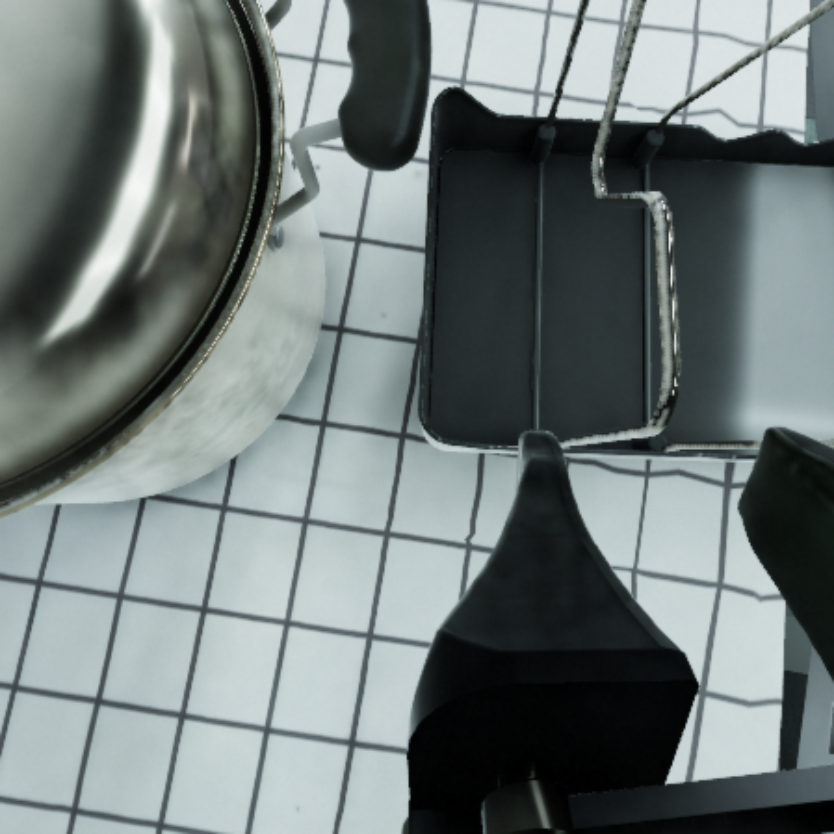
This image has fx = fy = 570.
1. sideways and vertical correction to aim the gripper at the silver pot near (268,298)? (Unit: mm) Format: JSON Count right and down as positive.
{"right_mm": -102, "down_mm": -6}
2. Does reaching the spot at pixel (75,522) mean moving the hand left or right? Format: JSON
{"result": "left"}
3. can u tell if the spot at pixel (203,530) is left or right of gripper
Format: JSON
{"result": "left"}
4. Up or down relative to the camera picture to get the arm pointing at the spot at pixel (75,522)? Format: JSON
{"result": "down"}
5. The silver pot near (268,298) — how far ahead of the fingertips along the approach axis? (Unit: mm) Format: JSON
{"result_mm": 94}
